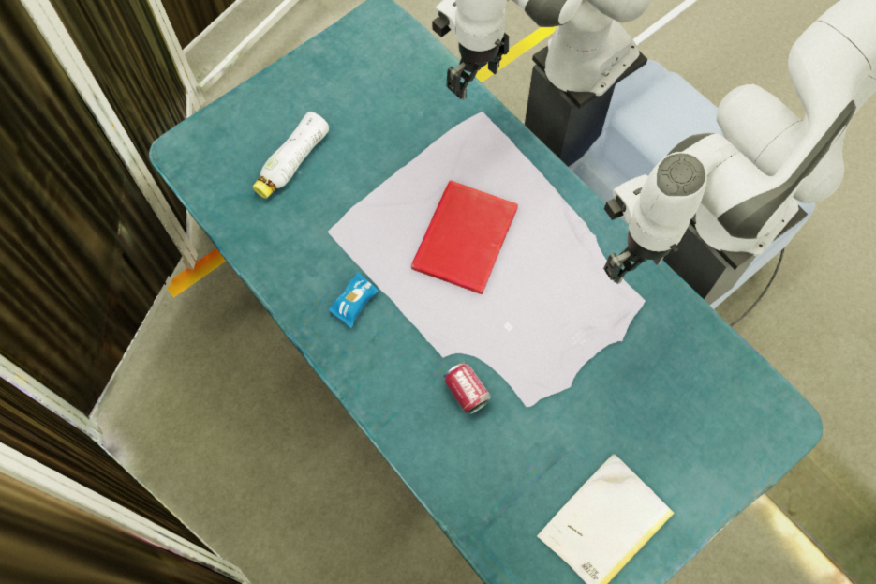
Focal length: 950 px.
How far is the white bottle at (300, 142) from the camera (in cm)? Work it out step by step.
Actual span ≈ 19.6 cm
Edges: (267, 184), (321, 117)
Span in pixels = √((321 - 267)² + (184 - 117)²) = 86 px
Depth = focal length · actual span / span in pixels = 950 · 19.6 / 86 = 216.5 cm
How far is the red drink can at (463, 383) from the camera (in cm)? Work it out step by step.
Actual span ≈ 9.8 cm
Edges: (453, 367), (480, 408)
Span in pixels = √((480 - 453)² + (408 - 367)²) = 49 px
Depth = focal length · actual span / span in pixels = 950 · 9.8 / 49 = 190.0 cm
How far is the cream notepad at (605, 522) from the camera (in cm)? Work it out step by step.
Actual span ≈ 21.3 cm
Edges: (567, 563), (644, 482)
Span in pixels = √((644 - 567)² + (563 - 482)²) = 112 px
Depth = focal length · actual span / span in pixels = 950 · 21.3 / 112 = 180.7 cm
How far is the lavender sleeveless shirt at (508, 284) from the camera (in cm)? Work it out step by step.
Actual span ≈ 58.6 cm
Edges: (402, 167), (582, 365)
Span in pixels = √((582 - 402)² + (365 - 167)²) = 268 px
Depth = focal length · actual span / span in pixels = 950 · 58.6 / 268 = 207.7 cm
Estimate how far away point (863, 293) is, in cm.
268.1
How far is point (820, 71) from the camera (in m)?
1.389
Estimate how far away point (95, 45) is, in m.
2.057
